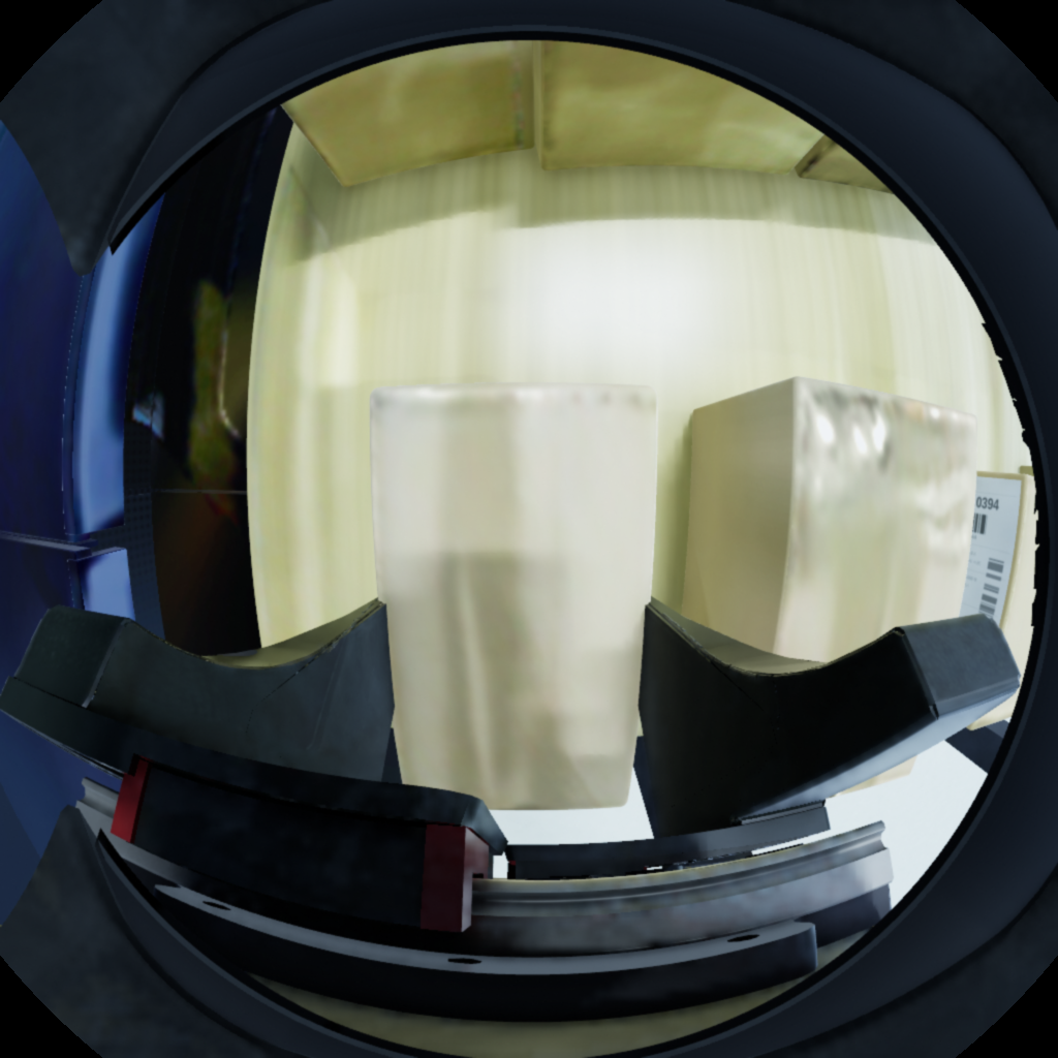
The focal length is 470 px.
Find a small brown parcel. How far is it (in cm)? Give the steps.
Pixel: (489, 588)
Opposite edges: (378, 596), (650, 596)
Apparent span = 650 - 378 = 272 px
True span ≈ 7.5 cm
Distance from the camera = focal length × true span / apparent span = 470 × 7.5 / 272 = 13.0 cm
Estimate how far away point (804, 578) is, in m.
0.113
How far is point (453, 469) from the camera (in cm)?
11.8
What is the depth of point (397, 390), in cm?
11.5
